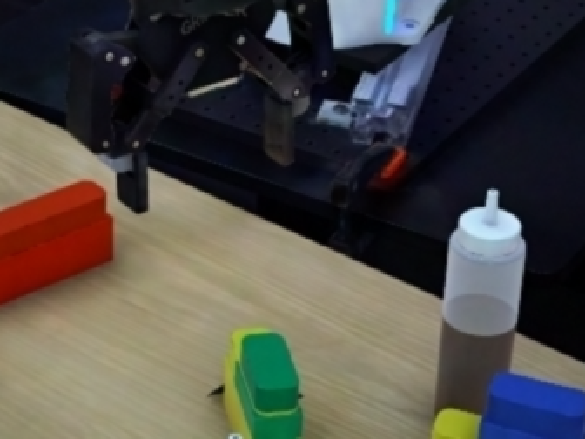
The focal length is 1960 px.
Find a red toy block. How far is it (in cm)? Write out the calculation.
Pixel: (77, 222)
Opposite edges: (12, 206), (44, 287)
Span in pixels = √((44 − 12)² + (287 − 206)²) = 87 px
Physical span ≈ 6.5 cm
Depth = focal length × physical span ÷ span in pixels = 1960 × 6.5 ÷ 87 = 146.4 cm
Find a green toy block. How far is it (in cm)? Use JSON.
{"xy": [268, 352], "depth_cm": 123.7}
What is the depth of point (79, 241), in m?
1.44
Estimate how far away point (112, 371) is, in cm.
134.4
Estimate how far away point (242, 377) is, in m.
1.25
